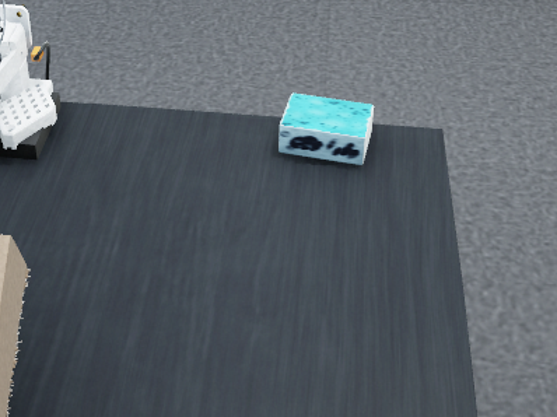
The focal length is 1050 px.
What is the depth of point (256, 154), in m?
0.888
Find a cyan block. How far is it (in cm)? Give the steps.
Pixel: (337, 123)
Edge pixels: (280, 122), (370, 135)
Size in the image = √((370 − 280)² + (135 − 122)²) = 91 px
Actual size ≈ 7.5 cm
Depth = focal length × actual size ÷ size in the image = 1050 × 7.5 ÷ 91 = 86.5 cm
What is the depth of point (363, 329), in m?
0.730
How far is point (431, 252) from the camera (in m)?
0.791
